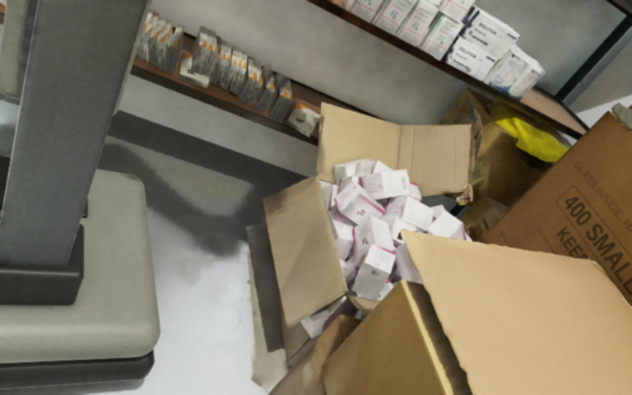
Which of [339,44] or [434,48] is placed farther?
[339,44]

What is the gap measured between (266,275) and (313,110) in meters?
0.557

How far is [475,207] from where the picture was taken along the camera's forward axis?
5.221ft

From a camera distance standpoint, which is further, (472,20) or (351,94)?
(351,94)

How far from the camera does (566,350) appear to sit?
2.277 ft

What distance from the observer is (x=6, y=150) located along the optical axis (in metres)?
1.286

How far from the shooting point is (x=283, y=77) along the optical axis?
4.695 feet

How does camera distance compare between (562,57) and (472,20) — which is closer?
(472,20)

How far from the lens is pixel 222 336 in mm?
1187

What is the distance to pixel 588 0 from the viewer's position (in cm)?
159.4

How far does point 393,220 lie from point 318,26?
0.735m

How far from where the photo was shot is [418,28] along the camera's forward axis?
4.075ft

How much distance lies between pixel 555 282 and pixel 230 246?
0.906m

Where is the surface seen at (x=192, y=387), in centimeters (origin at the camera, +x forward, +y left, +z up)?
(105.4, 27.6, -42.3)

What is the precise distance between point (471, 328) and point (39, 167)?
2.018 feet

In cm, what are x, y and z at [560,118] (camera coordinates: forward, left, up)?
(158.4, -82.1, 26.4)

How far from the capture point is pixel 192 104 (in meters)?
1.674
